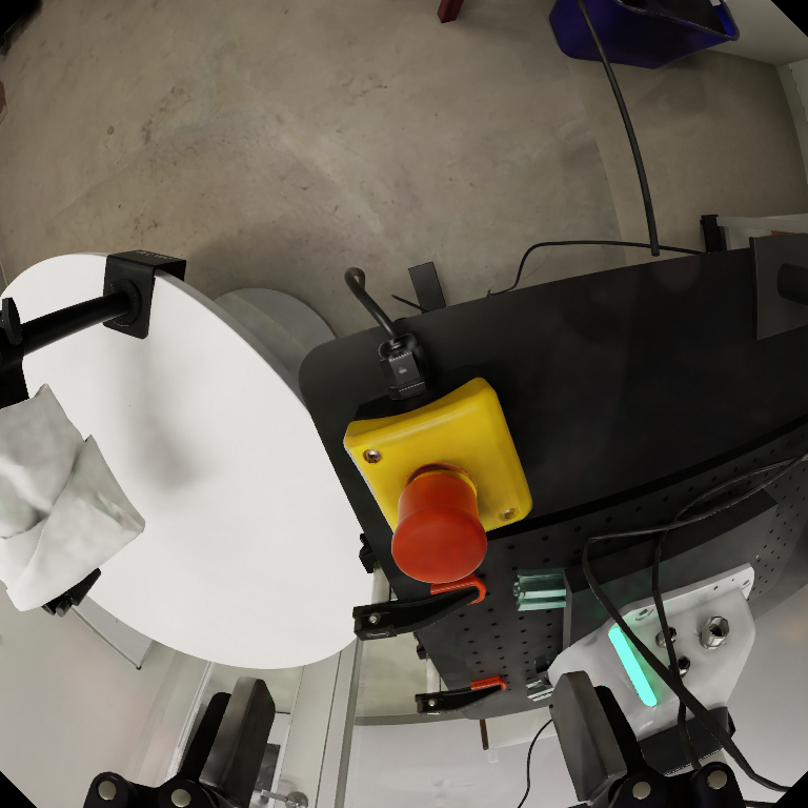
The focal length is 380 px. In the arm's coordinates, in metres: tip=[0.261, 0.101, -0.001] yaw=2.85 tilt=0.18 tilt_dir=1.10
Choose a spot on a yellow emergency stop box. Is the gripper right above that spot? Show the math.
Yellow emergency stop box: pixel (456, 402)
Where the gripper would land: (414, 565)
Gap right in the picture ≈ 0.016 m
Gap up in the picture ≈ 0.047 m
Picture right, in the arm's axes = (cos(yaw), sin(yaw)) = (cos(2.85), sin(2.85)) = (-0.958, 0.287)
Picture up, in the arm's axes = (-sin(yaw), cos(yaw)) = (-0.287, -0.958)
Move = gap right × picture right + gap up × picture up = 0.016 × (-0.958, 0.287) + 0.047 × (-0.287, -0.958) = (-0.029, -0.040) m
Target = tip + move = (0.261, 0.101) + (-0.029, -0.040) = (0.232, 0.061) m
Length of the move = √((-0.029)² + (-0.040)²) = 0.049 m
Lined up (within 0.02 m)? 0.049 ≥ 0.02, so no
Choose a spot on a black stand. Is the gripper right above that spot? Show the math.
Black stand: pixel (136, 280)
Where the gripper would land: (414, 565)
Gap right in the picture ≈ -0.305 m
Gap up in the picture ≈ 0.101 m
Picture right, in the arm's axes = (cos(yaw), sin(yaw)) = (cos(2.85), sin(2.85)) = (-0.958, 0.287)
Picture up, in the arm's axes = (-sin(yaw), cos(yaw)) = (-0.287, -0.958)
Move = gap right × picture right + gap up × picture up = -0.305 × (-0.958, 0.287) + 0.101 × (-0.287, -0.958) = (0.263, -0.184) m
Target = tip + move = (0.261, 0.101) + (0.263, -0.184) = (0.524, -0.083) m
Length of the move = √(0.263² + (-0.184)²) = 0.321 m
Lined up (within 0.02 m)? 0.321 ≥ 0.02, so no
